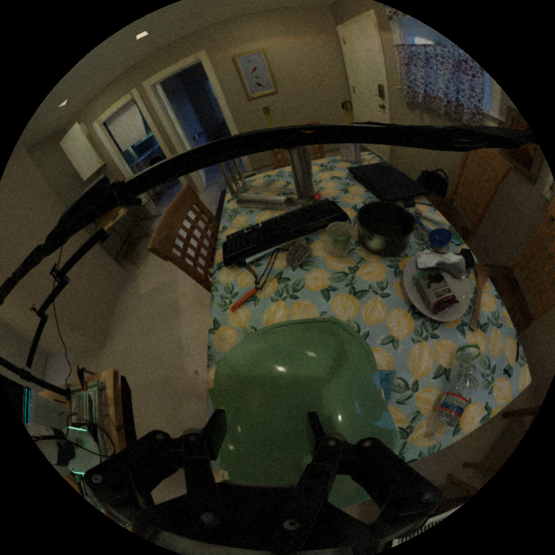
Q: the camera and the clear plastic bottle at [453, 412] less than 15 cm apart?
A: No
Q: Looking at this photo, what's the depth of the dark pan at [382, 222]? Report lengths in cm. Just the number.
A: 62.7
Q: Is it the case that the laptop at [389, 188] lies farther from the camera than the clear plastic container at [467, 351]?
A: Yes
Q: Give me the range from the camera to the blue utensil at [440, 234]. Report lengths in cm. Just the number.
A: 51.5
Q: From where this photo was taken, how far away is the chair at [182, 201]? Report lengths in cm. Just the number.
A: 76.7
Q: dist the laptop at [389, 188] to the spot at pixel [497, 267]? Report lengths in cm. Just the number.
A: 80.6
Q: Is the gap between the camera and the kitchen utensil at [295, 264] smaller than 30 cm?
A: No
